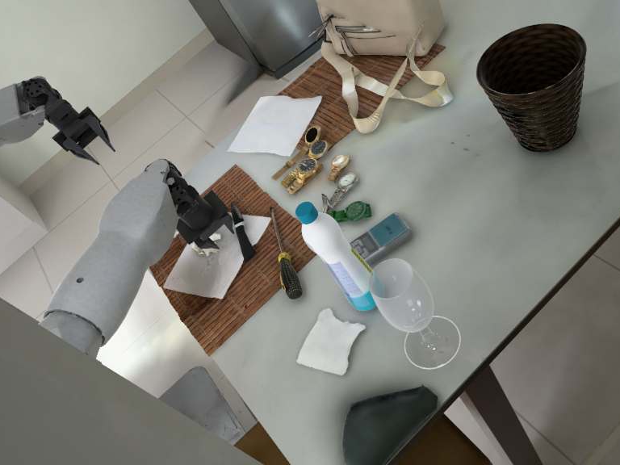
Query: What is the distance between the camera and the cleaner bottle @ x=354, y=279 in cm?
Result: ~101 cm
Query: does the beige handbag @ x=360, y=30 sit further than 100 cm away from the lens
Result: Yep
Query: What's nearer the camera in this picture, the pocket scale @ x=370, y=245 or the chunky gold watch @ x=307, y=175?
Result: The pocket scale
Query: please estimate depth for the green watch @ x=361, y=211
Use cm.
Result: ~121 cm
Query: Given 57 cm, is point x=119, y=454 nearer the camera than that?
Result: Yep
Query: nearer the camera? point x=349, y=156 or the dark brown woven basket @ x=550, y=59
Result: The dark brown woven basket @ x=550, y=59
Query: Can you tell how far point x=433, y=113 is from the camera in cm?
Result: ~131 cm
Query: Would point x=240, y=232 be farther from the viewpoint than point x=302, y=72?
Result: Nope
